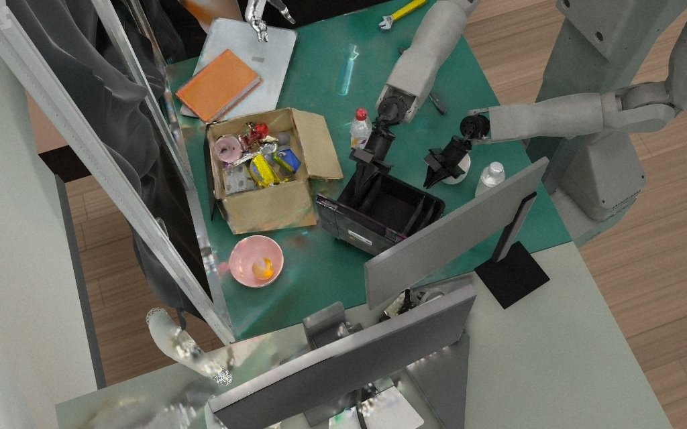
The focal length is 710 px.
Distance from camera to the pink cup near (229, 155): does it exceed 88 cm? yep
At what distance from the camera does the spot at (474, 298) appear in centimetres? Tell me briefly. 153 cm from the camera.
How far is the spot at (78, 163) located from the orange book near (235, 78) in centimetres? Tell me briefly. It comes to 102 cm.
